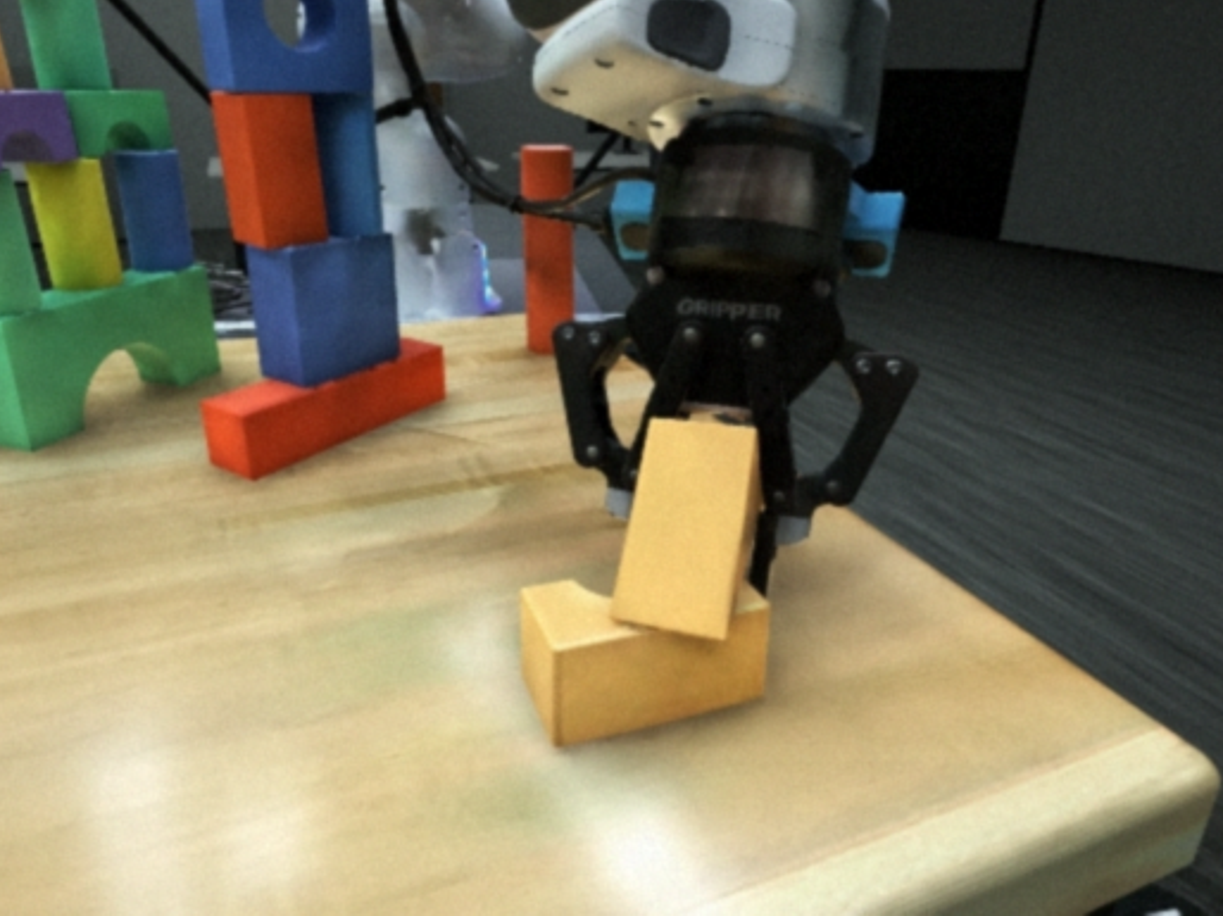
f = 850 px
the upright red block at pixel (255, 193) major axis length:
75 millimetres.
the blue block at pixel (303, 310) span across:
81 millimetres.
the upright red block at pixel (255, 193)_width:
50 millimetres.
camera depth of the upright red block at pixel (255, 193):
428 millimetres.
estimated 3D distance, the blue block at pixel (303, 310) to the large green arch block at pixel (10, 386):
165 millimetres.
